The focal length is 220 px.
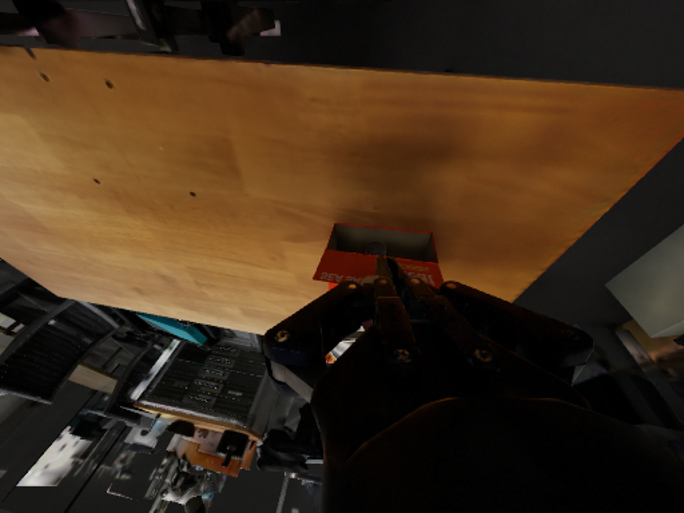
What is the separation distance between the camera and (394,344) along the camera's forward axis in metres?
0.07

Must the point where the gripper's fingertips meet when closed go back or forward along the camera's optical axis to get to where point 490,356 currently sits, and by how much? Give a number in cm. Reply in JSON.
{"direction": "back", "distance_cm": 10.0}

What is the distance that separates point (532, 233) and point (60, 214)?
0.77 metres

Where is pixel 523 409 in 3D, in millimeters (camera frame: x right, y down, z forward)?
(30, 25, 36)

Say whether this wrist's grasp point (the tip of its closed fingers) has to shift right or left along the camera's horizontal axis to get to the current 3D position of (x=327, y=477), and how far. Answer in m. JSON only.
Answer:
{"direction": "left", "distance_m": 0.036}

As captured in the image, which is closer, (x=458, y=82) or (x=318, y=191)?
(x=458, y=82)

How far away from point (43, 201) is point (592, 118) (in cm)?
76.9

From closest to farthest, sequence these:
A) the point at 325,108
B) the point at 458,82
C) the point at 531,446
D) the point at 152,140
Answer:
the point at 531,446 < the point at 458,82 < the point at 325,108 < the point at 152,140

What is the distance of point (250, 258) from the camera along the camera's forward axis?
39.9 cm

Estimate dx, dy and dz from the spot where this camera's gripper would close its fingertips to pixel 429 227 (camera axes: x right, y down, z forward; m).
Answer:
(0.083, -0.047, 0.121)

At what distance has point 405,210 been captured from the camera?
0.28 metres

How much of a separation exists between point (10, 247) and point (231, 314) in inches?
21.23

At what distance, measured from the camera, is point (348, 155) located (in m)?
0.24

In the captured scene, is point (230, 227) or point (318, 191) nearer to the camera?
point (318, 191)

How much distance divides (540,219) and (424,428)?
1.048 feet

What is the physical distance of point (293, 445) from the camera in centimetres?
146.4

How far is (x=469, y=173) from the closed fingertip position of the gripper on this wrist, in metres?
0.16

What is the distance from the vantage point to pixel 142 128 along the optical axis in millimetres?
264

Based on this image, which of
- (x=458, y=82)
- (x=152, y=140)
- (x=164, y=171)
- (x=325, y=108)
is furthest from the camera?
(x=164, y=171)

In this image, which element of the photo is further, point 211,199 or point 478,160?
point 211,199

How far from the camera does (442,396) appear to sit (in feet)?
0.21

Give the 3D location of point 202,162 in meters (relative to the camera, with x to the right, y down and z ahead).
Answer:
(-0.179, -0.121, 0.281)

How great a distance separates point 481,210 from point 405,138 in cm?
12.8

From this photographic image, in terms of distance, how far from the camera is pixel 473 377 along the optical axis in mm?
68

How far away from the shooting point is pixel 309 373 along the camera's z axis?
79 millimetres

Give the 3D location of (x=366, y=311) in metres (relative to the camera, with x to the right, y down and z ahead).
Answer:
(0.014, 0.031, 0.122)

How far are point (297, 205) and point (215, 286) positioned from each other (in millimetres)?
319
